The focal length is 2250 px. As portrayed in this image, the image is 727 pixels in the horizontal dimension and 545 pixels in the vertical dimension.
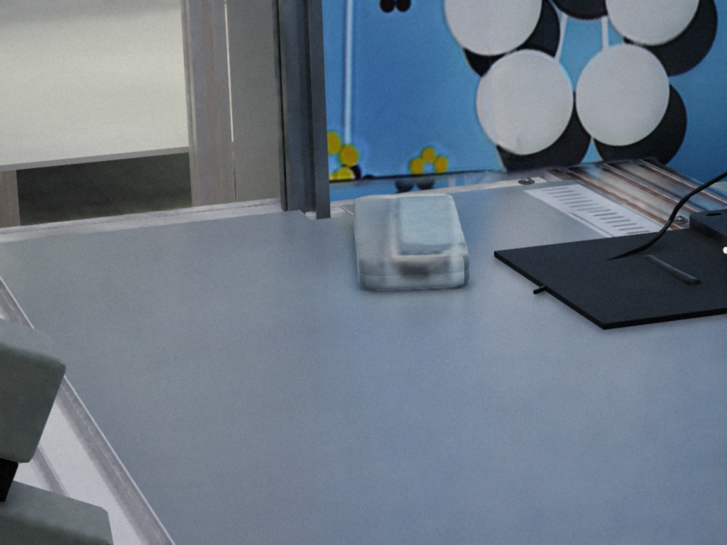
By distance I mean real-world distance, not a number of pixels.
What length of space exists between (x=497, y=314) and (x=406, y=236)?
0.418 ft

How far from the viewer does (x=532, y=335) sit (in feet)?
4.29

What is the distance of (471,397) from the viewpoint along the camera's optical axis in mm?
1205

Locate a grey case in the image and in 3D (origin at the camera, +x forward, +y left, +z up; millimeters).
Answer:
[402,226], at (1483, -26, 31)

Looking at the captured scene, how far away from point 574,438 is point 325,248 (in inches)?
16.30

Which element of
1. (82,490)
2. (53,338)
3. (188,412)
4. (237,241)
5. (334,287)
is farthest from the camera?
(237,241)

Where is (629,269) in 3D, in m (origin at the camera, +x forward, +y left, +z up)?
(1.424, -0.168, 0.002)

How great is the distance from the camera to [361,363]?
1.27 m

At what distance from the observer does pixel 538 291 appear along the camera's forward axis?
1387 mm

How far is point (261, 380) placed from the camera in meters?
1.25

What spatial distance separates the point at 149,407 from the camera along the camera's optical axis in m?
1.21

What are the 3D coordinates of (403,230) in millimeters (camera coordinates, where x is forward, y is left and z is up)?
(1471, -26, 27)

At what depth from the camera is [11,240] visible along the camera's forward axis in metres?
1.59

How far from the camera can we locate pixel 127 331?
1346 mm

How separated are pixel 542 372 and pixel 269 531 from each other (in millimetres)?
262

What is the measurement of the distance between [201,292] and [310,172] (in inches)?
9.30

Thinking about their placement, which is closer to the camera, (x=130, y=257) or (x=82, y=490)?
(x=82, y=490)

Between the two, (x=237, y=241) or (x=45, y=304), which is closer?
(x=45, y=304)
